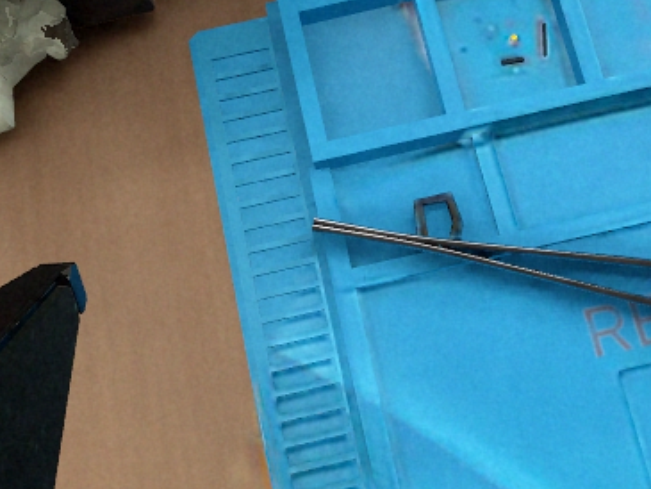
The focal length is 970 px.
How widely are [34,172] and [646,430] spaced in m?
0.176

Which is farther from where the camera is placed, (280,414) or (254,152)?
(254,152)

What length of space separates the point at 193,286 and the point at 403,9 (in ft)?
0.320

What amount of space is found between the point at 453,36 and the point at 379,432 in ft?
0.366

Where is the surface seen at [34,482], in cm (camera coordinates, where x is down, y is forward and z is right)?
(2.0, 8.6, -2.5)

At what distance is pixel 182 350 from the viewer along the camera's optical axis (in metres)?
0.253

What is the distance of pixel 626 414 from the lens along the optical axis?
23.7 cm

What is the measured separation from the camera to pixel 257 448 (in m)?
0.245

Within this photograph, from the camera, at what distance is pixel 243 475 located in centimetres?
24.3

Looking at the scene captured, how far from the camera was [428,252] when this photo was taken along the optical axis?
0.823ft

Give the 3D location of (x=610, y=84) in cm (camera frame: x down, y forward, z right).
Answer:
(-4.3, 25.3, 7.6)

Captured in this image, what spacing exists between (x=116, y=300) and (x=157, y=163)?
0.039m

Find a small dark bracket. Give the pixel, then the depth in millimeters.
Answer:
[418, 216], 252 millimeters

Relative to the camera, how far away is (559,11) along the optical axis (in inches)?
10.40

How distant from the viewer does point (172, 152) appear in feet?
0.882

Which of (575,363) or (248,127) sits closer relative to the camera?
(575,363)

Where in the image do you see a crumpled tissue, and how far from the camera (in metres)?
(4, 29), 0.249 metres

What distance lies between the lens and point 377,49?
10.65 inches

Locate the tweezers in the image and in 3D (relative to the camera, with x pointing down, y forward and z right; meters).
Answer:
(336, 229), at (-0.004, 0.244, 0.003)

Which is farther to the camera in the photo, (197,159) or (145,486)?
(197,159)
